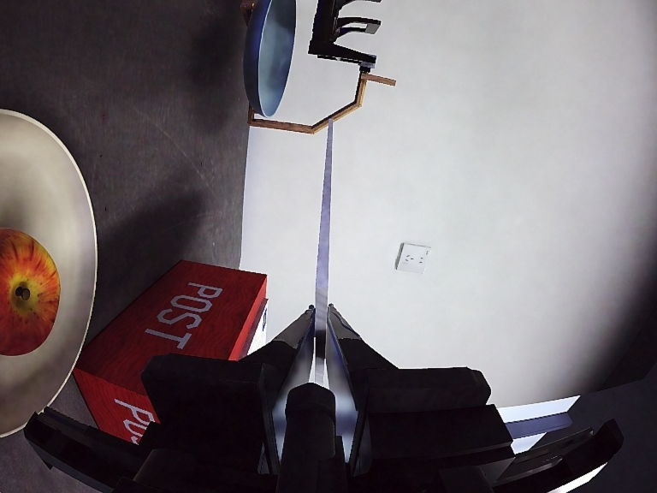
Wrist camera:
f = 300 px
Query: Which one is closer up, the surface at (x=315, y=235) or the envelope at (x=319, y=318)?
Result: the envelope at (x=319, y=318)
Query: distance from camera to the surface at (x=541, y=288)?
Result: 87.0 cm
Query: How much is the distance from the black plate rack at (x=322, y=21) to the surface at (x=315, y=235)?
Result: 58.5 cm
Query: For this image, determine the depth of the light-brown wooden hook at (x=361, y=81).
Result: 35.1 cm
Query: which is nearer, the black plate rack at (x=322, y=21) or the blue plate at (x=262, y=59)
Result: the black plate rack
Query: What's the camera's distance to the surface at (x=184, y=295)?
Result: 33.4 cm
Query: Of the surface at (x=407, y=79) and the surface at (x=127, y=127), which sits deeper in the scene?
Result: the surface at (x=407, y=79)
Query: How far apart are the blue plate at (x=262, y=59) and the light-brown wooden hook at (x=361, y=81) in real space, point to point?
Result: 13.9 cm
